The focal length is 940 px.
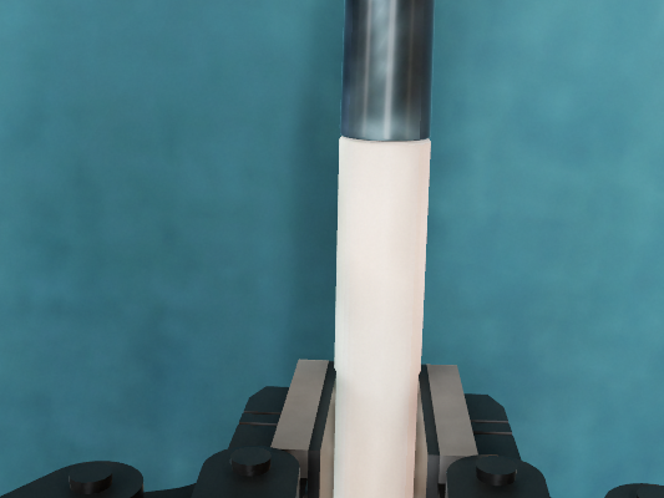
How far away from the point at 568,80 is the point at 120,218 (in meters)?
0.106

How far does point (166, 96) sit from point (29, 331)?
6.6 cm

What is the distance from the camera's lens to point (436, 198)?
21.2 cm

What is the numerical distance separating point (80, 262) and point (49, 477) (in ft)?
0.370

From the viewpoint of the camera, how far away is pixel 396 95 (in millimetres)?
135

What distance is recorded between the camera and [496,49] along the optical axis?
203 millimetres

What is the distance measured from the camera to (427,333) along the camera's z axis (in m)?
0.220

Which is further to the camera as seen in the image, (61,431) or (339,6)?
(61,431)

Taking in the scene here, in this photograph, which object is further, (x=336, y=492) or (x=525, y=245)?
(x=525, y=245)

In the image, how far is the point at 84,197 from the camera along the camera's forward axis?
216 mm

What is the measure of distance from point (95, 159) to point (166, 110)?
0.066ft

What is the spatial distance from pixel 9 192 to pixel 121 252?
29 millimetres

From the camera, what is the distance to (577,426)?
0.223 meters

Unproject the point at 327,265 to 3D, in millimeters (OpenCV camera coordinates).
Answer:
(-1, 4, 217)

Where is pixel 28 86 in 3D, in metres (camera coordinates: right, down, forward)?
(-0.068, -0.036, 0.211)

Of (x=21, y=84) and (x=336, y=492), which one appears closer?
(x=336, y=492)

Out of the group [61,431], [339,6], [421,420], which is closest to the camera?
[421,420]

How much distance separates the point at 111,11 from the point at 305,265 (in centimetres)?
7.1

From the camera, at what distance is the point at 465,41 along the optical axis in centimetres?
20.3

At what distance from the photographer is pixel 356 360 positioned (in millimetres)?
146

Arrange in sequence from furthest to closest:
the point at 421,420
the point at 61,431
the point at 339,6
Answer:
the point at 61,431 → the point at 339,6 → the point at 421,420

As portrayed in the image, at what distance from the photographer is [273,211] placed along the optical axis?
0.215m

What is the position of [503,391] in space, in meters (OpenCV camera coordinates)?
(0.041, 0.034, 0.222)
